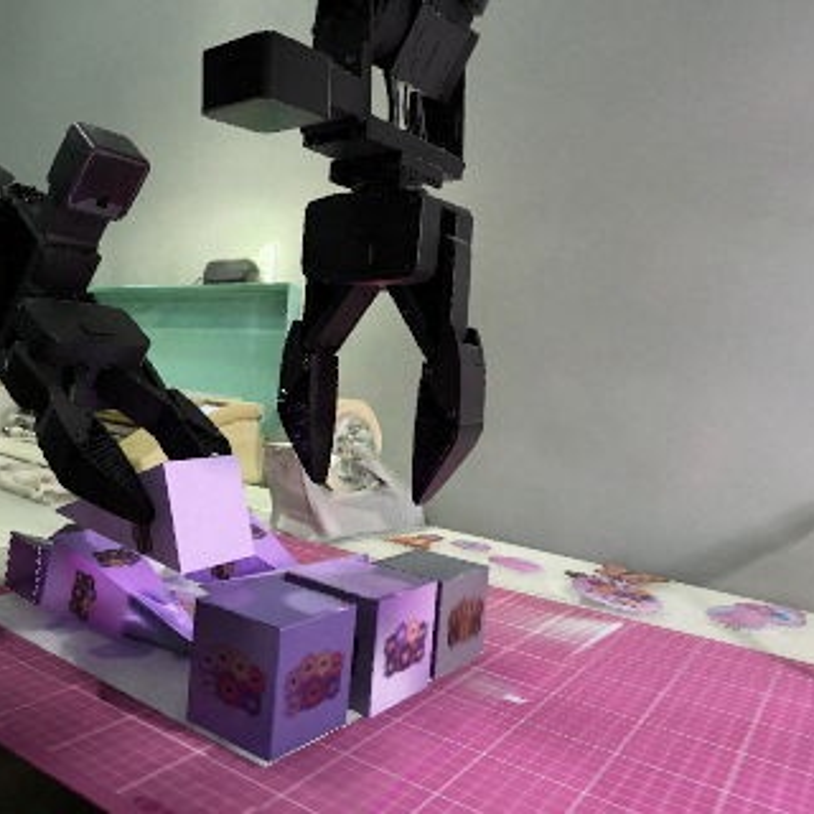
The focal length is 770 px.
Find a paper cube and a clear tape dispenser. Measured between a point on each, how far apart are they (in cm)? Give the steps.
Paper cube: at (288, 637), depth ≈ 35.7 cm
Clear tape dispenser: at (324, 512), depth ≈ 82.5 cm
Offset in the image plane ≈ 3.2 cm
Depth offset = 82.5 − 35.7 = 46.8 cm
Straight-line distance = √(offset in the image plane² + depth offset²) = √(3.2² + 46.8²) = 46.9 cm
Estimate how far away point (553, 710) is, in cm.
44.1
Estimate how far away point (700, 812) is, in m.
0.35
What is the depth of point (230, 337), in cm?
112.2
